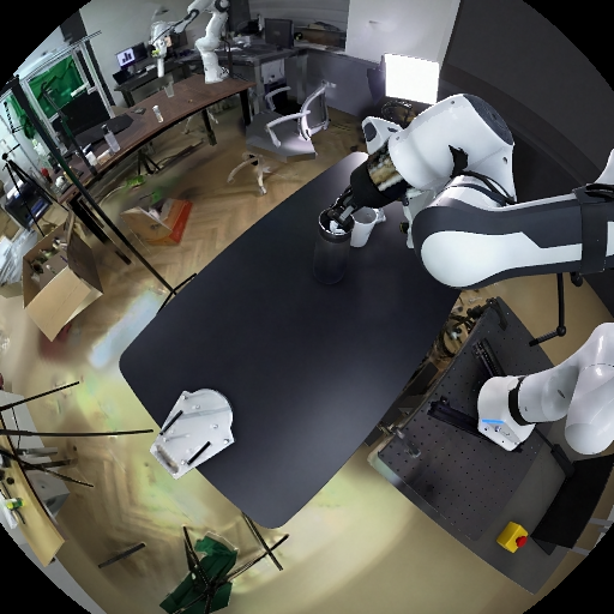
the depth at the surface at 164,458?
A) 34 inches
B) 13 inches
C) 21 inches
C
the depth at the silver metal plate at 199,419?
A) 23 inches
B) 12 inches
A
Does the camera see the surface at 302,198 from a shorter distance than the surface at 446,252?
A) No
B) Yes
A
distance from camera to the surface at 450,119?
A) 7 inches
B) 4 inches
A
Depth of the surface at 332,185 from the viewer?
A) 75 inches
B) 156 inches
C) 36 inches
C
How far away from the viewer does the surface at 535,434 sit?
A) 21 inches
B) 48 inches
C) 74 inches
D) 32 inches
A
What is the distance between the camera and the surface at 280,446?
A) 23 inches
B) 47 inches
A
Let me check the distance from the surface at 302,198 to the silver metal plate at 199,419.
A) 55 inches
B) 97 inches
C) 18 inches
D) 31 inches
D
